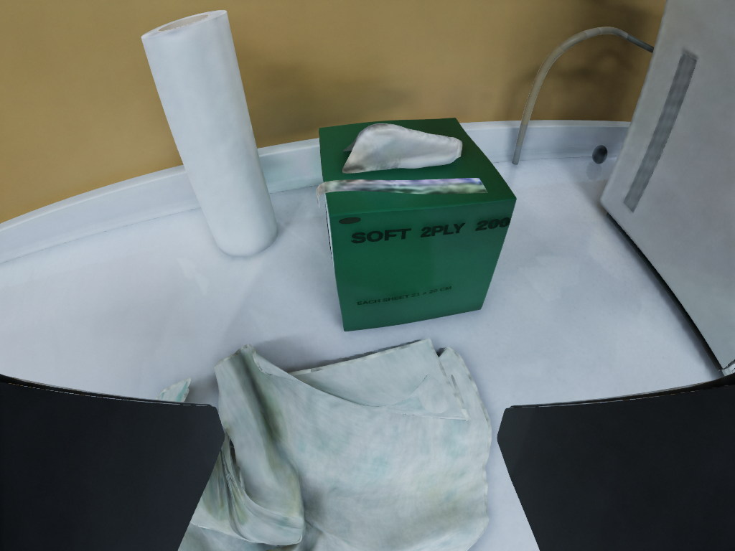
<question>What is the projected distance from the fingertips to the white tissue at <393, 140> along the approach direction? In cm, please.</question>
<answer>16.5</answer>
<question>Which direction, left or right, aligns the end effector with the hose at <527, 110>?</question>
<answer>right</answer>
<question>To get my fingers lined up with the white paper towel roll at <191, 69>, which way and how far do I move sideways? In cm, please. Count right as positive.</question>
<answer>-11.6</answer>
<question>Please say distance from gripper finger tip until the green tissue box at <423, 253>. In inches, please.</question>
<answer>6.6</answer>
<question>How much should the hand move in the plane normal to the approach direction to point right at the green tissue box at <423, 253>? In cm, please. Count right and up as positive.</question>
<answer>(3.8, -1.1)</answer>
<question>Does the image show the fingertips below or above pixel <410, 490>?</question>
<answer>above</answer>
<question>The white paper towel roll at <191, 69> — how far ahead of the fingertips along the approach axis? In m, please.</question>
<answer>0.178</answer>
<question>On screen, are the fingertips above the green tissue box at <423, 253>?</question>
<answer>no</answer>
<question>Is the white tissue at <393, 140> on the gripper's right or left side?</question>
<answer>right</answer>
